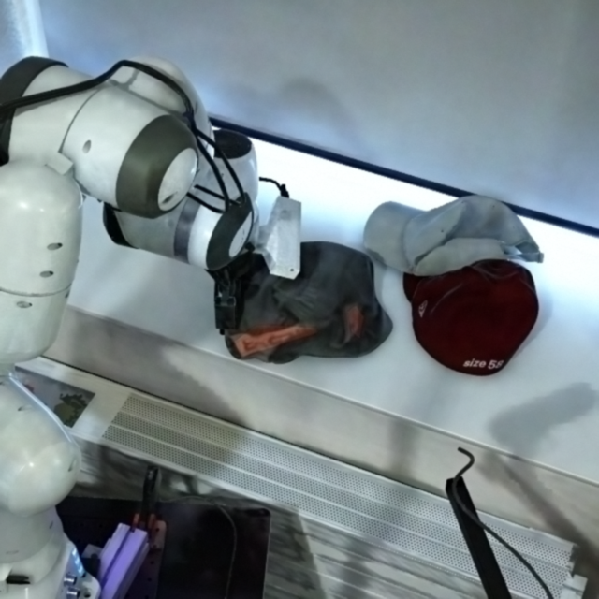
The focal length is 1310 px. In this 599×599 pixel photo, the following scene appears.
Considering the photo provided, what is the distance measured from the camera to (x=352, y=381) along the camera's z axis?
6.234 ft

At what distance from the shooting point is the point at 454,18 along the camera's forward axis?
6.179 ft

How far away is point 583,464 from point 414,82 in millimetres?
627

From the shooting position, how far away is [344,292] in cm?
190.8

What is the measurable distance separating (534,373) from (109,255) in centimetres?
68.3

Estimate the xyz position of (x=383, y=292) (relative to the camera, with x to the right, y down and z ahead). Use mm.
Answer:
(129, -11, 2021)

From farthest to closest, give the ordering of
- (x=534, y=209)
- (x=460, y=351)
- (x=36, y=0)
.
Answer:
(x=36, y=0) > (x=534, y=209) > (x=460, y=351)

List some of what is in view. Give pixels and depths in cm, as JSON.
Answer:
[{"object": "grey cap", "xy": [401, 243], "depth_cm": 203.8}, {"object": "dark red cap", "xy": [474, 342], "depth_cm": 188.0}]

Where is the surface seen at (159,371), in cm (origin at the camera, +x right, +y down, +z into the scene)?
(-21.9, 11.2, 205.2)

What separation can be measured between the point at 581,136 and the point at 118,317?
74.2 centimetres

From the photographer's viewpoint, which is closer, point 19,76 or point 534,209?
point 19,76

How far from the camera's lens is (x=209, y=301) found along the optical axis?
200.1 cm

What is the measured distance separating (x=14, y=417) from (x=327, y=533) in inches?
28.90

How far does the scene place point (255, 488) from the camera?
197.0 centimetres

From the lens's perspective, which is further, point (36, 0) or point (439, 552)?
point (36, 0)

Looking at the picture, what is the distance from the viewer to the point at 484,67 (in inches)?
75.70

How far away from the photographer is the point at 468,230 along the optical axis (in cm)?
206.7

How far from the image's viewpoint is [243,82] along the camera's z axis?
213.8 centimetres
